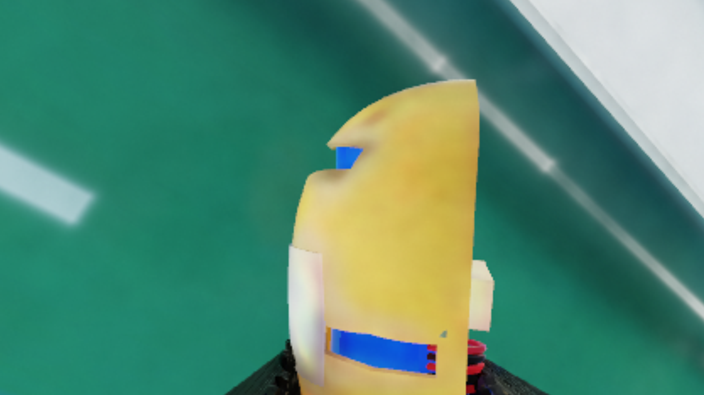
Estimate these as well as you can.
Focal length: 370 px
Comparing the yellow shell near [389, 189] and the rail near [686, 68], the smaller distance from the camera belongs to the yellow shell.
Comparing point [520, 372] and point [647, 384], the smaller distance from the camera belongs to point [520, 372].
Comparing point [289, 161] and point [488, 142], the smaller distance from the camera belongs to point [289, 161].
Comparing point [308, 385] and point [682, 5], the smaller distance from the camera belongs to point [308, 385].
